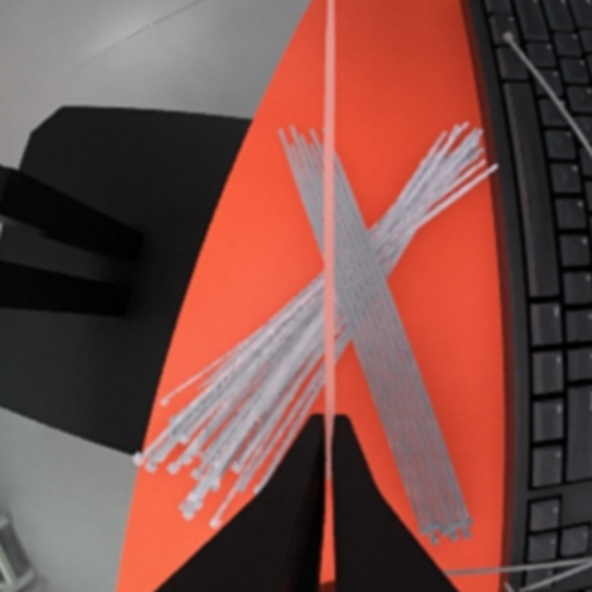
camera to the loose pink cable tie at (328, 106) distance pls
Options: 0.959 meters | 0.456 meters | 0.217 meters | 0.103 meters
0.103 meters
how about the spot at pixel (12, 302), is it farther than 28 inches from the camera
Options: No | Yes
No
